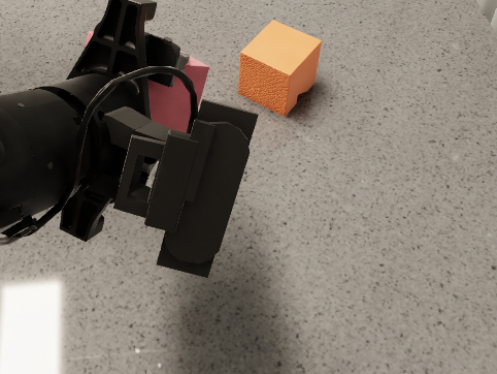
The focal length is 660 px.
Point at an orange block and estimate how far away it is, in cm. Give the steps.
Location: (267, 64)
Endpoints: (259, 104), (296, 30)
Apparent span = √((296 - 259)² + (104 - 30)²) = 83 px
Actual span ≈ 8.5 cm
Distance = focal length · actual span / apparent span = 660 · 8.5 / 83 = 67.6 cm
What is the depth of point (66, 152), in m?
0.29
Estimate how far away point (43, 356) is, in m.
0.52
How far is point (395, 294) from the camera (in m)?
0.55
